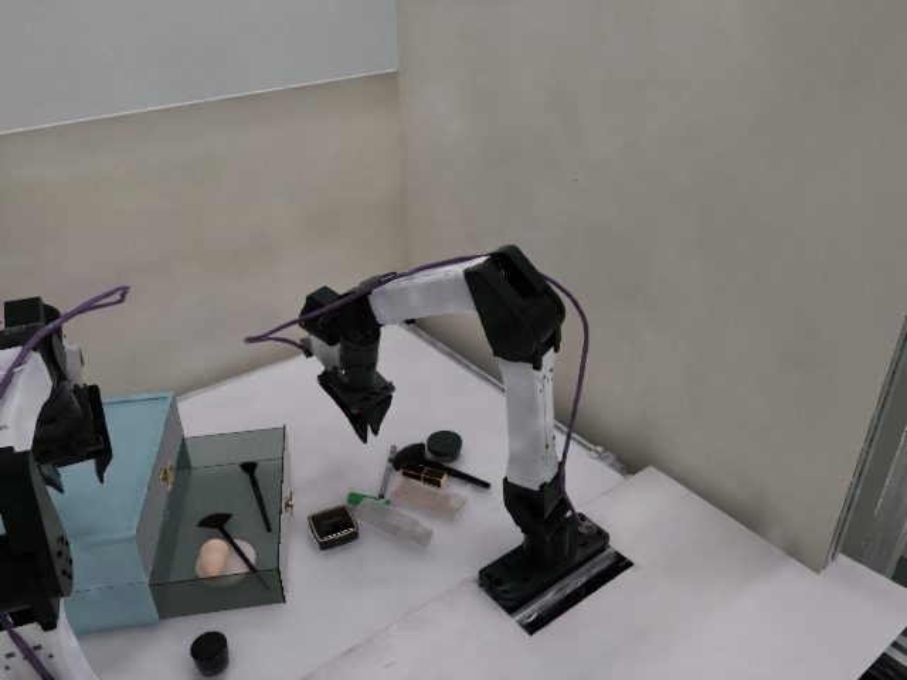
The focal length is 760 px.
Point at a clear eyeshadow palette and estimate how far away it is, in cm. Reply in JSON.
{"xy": [430, 496], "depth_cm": 122.4}
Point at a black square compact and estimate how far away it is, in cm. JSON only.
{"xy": [345, 524], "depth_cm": 115.4}
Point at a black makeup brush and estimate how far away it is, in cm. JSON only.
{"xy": [414, 449], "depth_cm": 132.8}
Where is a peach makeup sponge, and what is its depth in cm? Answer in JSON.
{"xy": [217, 554], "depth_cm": 107.4}
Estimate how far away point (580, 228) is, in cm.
125.2
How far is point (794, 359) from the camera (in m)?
1.001
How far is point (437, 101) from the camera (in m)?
1.462
